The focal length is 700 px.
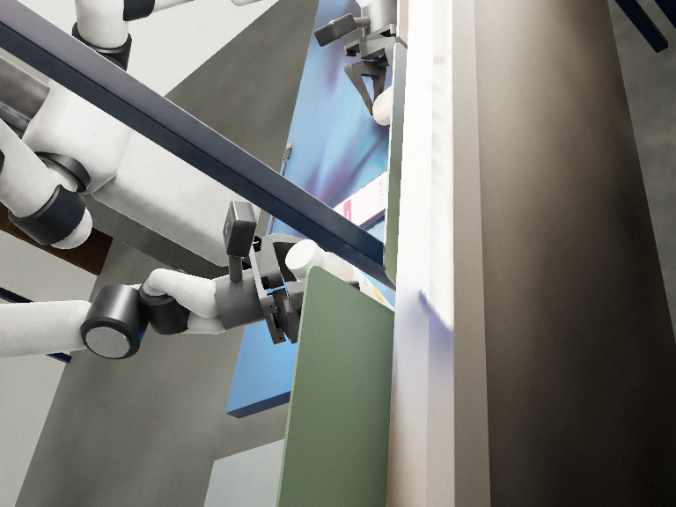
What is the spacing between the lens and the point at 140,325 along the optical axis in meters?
0.728

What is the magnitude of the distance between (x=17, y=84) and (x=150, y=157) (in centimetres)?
22.3

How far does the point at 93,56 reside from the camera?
0.437 meters

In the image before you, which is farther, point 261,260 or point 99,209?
point 99,209

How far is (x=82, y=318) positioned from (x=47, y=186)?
13.58 inches

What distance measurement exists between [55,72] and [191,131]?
0.093 meters

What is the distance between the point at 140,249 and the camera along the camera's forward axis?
1.320m

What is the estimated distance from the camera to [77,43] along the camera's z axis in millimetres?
431

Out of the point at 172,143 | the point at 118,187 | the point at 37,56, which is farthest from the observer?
the point at 118,187

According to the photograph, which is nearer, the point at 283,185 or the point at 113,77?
the point at 113,77

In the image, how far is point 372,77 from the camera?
1030 mm

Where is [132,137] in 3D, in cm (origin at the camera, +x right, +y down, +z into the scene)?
(-33.2, -18.7, 111.9)

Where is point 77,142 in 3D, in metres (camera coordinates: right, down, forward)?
(-0.381, -0.163, 1.011)

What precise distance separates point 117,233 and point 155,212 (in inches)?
7.20

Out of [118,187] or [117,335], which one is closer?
[117,335]

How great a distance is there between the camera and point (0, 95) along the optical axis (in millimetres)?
1019

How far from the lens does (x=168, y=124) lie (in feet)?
1.520

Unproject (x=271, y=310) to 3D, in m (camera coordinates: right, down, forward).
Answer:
(-0.066, 0.056, 0.691)

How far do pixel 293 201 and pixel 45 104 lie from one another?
666 mm

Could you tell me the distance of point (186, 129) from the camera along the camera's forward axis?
47.3 cm

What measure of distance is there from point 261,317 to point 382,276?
0.575ft

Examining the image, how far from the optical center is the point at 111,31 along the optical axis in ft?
3.609

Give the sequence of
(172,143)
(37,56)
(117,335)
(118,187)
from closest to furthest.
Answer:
(37,56) < (172,143) < (117,335) < (118,187)
